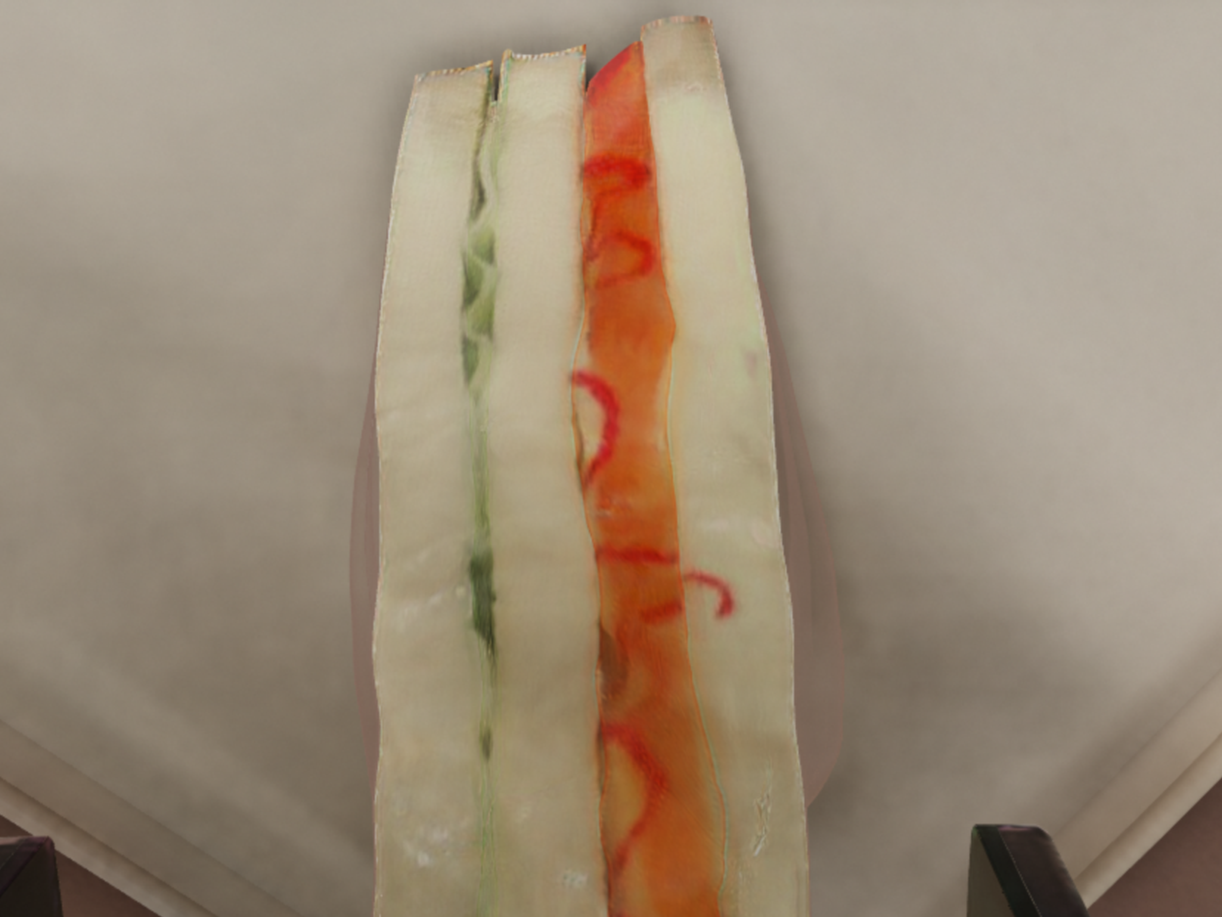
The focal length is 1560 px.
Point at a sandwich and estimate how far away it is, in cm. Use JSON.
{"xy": [533, 718], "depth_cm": 17.5}
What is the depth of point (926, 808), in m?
0.271
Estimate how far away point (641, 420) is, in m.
0.193
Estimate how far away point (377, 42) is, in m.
0.230
